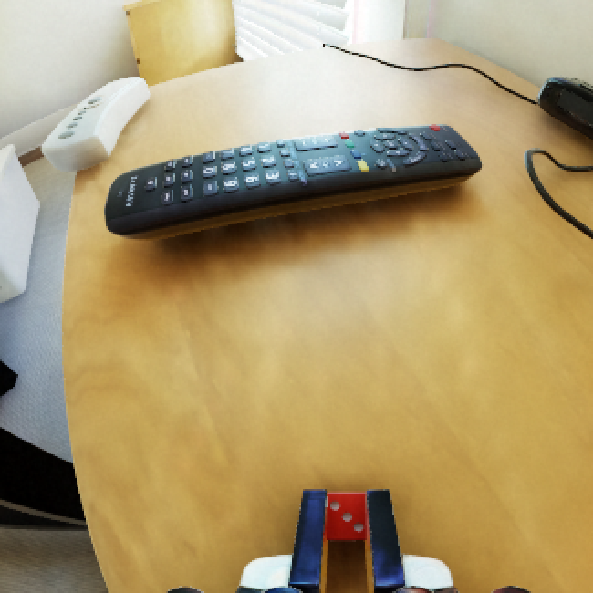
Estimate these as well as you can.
**Say the depth of the black remote control at pixel (327, 163). (Unit: centimeters) Round it.**
Approx. 18 cm.

**Please estimate how far the spot at pixel (70, 477) lies from the black remote control at pixel (327, 163). (Unit: centimeters) Round it.**
Approx. 63 cm.

**how far apart the spot at pixel (316, 183) and the white controller at pixel (117, 104)
(Unit: centimeters) Round it.**
Approx. 22 cm.

**From where this photo was taken, how far away is the white controller at pixel (117, 104) (centimeters)? Round it.**
Approx. 26 cm.

